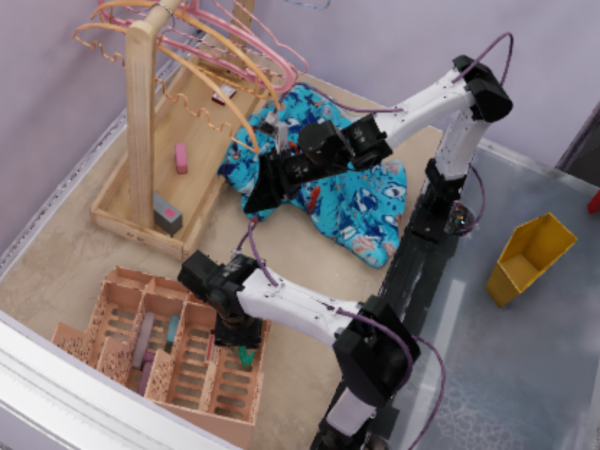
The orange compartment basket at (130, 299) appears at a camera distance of 1.24 m.
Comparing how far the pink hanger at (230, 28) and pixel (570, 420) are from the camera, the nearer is the pink hanger at (230, 28).
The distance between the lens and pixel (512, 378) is 1.30 m.
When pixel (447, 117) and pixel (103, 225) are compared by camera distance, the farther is pixel (447, 117).
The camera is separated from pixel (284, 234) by 1.42 m.
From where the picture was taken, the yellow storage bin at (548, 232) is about 1.39 m away.
